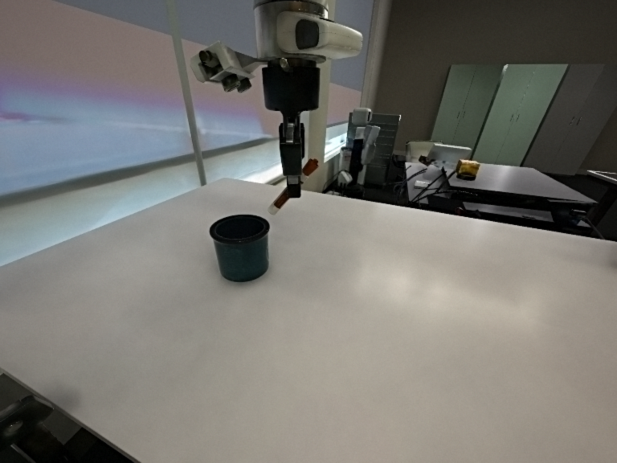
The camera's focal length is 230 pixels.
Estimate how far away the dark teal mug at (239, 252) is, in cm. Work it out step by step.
Real size: about 12.9 cm
Edge pixels: (239, 214), (239, 282)
Size in pixels = 282 - 214 = 68 px
Distance = focal length * real size / size in pixels = 230 * 12.9 / 68 = 43.6 cm
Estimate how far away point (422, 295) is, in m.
0.411
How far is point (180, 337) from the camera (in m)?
0.321
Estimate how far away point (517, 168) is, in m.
1.410
